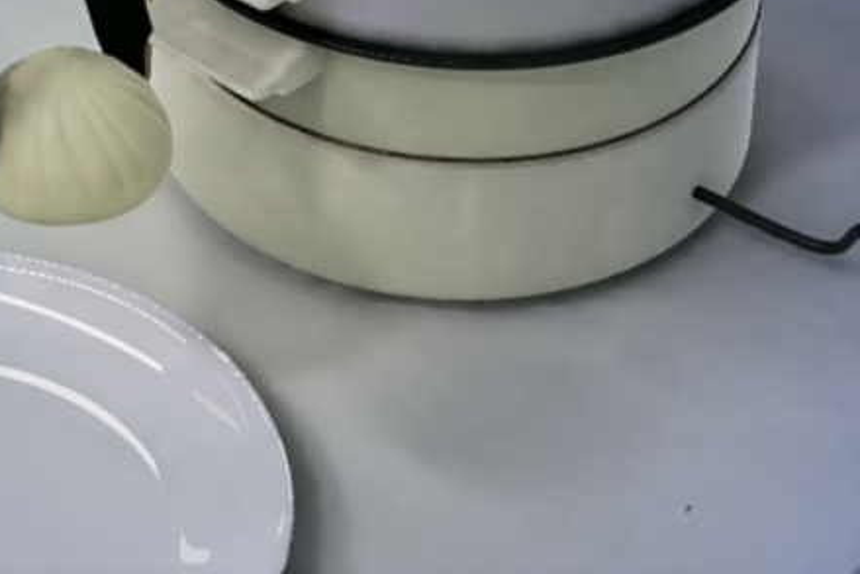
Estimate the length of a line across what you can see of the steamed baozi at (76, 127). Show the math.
Real size ~ 6.8 cm
Endpoints: (52, 226), (96, 51)
Size in pixels = sqrt((96 - 52)**2 + (226 - 51)**2) = 180 px
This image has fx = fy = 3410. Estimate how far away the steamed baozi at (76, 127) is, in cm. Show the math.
Distance from the camera = focal length * real size / size in pixels = 3410 * 6.8 / 180 = 128.8 cm
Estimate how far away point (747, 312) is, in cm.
149.8
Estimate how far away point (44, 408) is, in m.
1.437
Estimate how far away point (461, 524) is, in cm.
139.6
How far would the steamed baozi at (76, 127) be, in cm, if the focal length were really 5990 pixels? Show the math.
Distance from the camera = focal length * real size / size in pixels = 5990 * 6.8 / 180 = 226.3 cm
